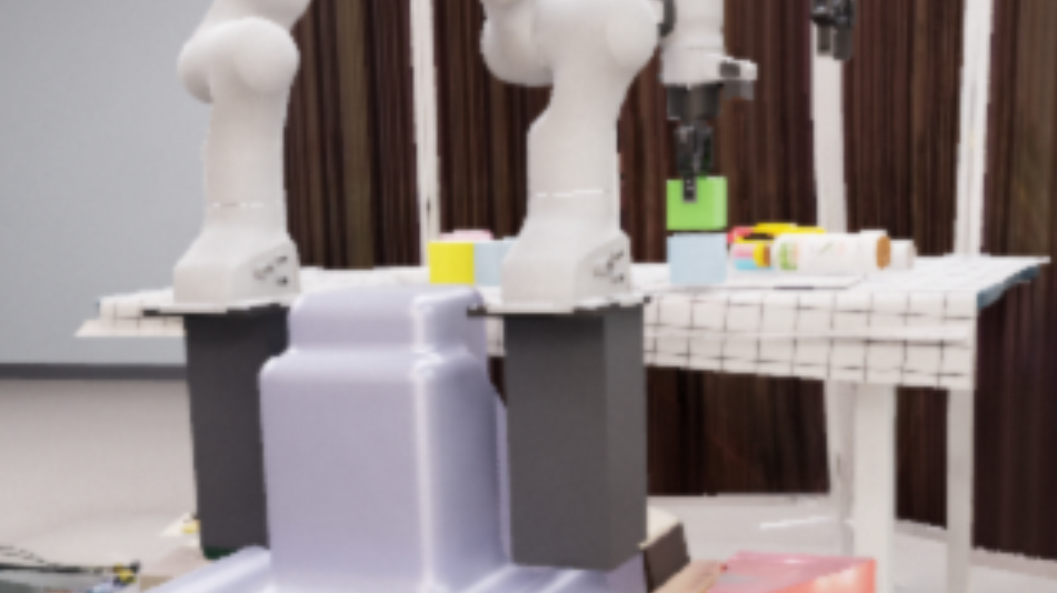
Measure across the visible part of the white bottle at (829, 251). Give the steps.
Actual size ≈ 20.1 cm
Opposite edges: (763, 251), (889, 251)
Size in the image = 889 − 763 = 126 px
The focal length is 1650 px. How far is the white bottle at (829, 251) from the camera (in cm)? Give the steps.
Depth = focal length × actual size ÷ size in the image = 1650 × 20.1 ÷ 126 = 263.2 cm
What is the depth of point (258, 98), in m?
2.224
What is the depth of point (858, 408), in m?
2.535
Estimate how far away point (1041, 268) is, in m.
2.782
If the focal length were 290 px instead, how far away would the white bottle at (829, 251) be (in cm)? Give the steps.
Depth = focal length × actual size ÷ size in the image = 290 × 20.1 ÷ 126 = 46.3 cm
